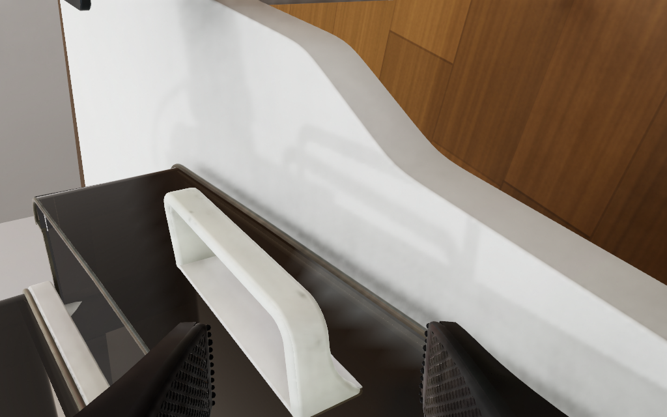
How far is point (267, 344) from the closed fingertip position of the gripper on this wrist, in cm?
7.4

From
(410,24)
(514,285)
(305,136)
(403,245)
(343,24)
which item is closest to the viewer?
(514,285)

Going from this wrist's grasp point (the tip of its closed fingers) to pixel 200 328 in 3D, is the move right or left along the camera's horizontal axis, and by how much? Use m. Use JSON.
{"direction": "left", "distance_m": 0.020}

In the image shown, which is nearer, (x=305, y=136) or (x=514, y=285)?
(x=514, y=285)

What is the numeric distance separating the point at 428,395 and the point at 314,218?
0.15 meters

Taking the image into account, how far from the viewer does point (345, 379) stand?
16.0 cm

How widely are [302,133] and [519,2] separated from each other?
0.85 metres

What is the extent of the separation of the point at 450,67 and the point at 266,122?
3.010 feet

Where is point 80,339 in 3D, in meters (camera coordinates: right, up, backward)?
(-0.118, -0.061, -0.260)

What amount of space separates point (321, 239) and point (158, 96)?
18.3 centimetres

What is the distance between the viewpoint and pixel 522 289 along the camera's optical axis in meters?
0.17

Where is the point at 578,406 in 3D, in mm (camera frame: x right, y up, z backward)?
(70, -57, -159)

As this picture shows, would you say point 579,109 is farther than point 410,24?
No

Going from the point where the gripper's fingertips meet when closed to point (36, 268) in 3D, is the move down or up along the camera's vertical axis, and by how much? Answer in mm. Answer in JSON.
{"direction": "down", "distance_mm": 78}

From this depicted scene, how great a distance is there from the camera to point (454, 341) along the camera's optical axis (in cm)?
9.4

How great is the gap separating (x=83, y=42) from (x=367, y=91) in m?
0.36

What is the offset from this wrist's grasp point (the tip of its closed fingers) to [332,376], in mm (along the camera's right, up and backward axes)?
(3, -17, -43)

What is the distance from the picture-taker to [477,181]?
0.645 feet

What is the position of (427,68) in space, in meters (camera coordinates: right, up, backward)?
(0.195, 0.290, -1.156)

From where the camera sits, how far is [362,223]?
0.22 meters

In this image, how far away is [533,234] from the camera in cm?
17.1

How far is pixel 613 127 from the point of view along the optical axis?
878 mm

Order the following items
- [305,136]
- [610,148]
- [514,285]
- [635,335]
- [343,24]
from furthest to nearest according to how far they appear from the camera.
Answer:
1. [343,24]
2. [610,148]
3. [305,136]
4. [514,285]
5. [635,335]

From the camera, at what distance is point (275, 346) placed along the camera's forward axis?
0.18 m

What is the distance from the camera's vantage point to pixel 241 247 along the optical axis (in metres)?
0.17

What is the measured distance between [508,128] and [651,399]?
94.6 cm

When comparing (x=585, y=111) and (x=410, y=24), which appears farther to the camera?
(x=410, y=24)
